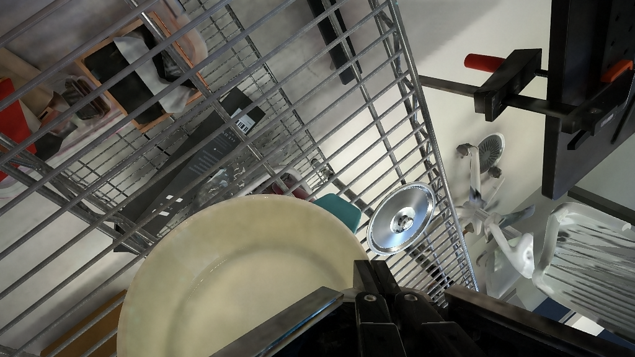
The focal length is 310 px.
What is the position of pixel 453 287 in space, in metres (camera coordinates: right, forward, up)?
(0.053, 0.119, -0.042)

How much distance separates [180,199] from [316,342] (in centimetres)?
68.6

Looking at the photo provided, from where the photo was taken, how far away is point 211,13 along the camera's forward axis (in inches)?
7.16

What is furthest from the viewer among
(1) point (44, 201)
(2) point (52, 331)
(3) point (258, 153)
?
(2) point (52, 331)

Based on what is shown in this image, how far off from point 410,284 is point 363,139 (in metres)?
1.137

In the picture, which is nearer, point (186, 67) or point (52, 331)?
point (186, 67)

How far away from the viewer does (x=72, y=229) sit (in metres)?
0.877

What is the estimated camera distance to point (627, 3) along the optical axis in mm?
285

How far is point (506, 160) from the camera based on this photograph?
1.751 meters

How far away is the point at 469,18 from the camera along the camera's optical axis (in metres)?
1.174

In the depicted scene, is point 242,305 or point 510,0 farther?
point 510,0

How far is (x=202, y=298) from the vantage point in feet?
0.677

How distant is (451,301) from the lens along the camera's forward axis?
0.114m

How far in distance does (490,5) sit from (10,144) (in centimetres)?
147.2

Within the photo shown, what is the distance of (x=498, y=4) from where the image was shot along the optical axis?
1.205 metres

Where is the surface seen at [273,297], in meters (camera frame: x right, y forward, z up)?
(-0.030, 0.208, -0.080)

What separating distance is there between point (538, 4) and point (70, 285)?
203.8 centimetres
